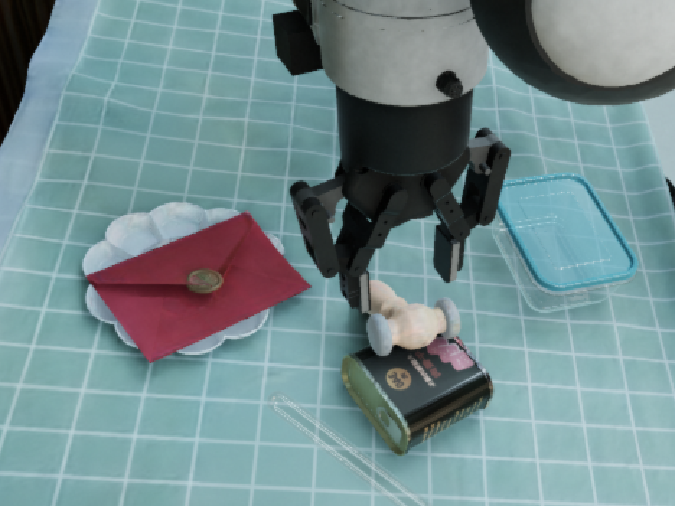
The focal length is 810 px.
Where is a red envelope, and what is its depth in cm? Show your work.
Position in the image: (199, 290)
Opposite edges: (117, 319), (275, 247)
Size in pixels = √((275 − 117)² + (319 − 247)²) = 174 px
Real size ≈ 16.0 cm
Depth = focal length × real size ÷ size in pixels = 810 × 16.0 ÷ 174 = 74.5 cm
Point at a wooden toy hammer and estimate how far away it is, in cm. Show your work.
Position in the image: (418, 319)
Opposite edges: (369, 317), (460, 317)
Size in pixels = 460 − 369 = 91 px
Real size ≈ 7.6 cm
Depth = focal length × real size ÷ size in pixels = 810 × 7.6 ÷ 91 = 67.6 cm
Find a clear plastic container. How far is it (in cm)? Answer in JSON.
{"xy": [527, 281], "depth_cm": 78.7}
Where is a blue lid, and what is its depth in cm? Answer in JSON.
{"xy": [557, 222], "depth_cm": 80.6}
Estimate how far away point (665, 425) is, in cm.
75.8
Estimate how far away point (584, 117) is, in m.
1.007
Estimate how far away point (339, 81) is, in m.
0.408
